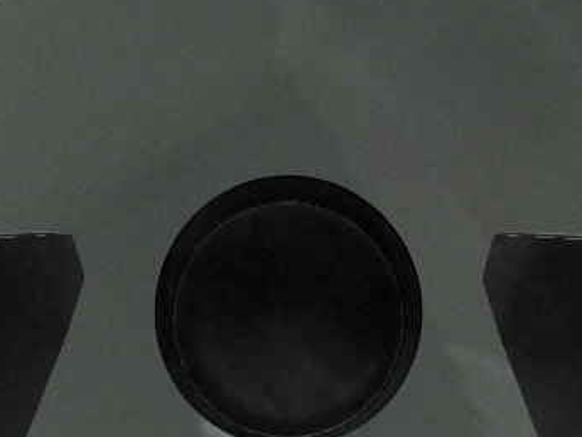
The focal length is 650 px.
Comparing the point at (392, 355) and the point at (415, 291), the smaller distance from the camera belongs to the point at (392, 355).
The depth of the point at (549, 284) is 9.3 centimetres.
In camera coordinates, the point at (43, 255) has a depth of 10.2 centimetres.
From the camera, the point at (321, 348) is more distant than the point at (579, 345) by 3.5 centimetres.
